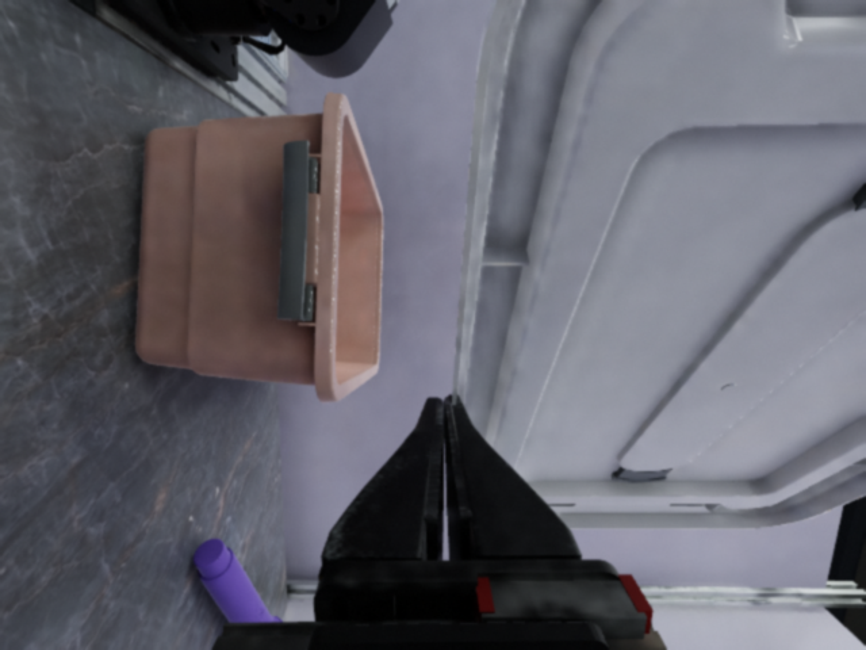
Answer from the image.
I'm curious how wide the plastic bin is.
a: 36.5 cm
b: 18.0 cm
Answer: b: 18.0 cm
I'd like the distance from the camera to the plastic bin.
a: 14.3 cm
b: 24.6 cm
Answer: b: 24.6 cm
